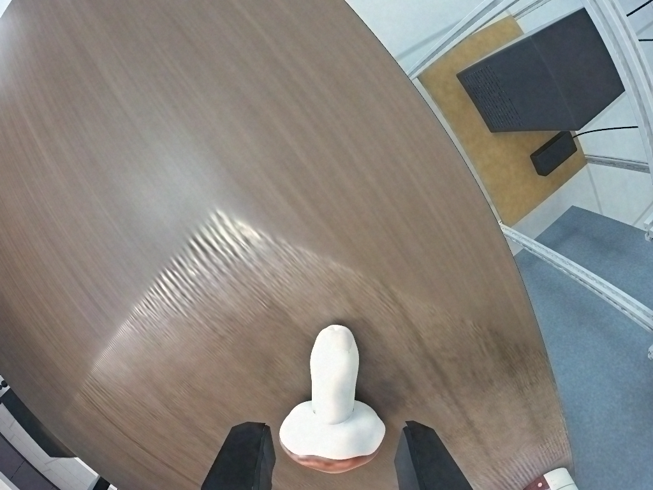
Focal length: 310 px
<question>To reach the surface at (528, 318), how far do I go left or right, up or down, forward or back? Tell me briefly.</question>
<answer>Go 4.4 in to the right, 0.8 in up and 2.0 in forward.</answer>
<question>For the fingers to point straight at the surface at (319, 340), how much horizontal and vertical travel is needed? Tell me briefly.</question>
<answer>Go 0.3 in to the left and 0.9 in up.</answer>
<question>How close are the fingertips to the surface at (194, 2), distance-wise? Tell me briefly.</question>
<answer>Close to 7.7 in.</answer>
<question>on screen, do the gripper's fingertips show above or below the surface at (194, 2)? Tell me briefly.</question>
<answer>In the shot, the gripper's fingertips are below the surface at (194, 2).</answer>
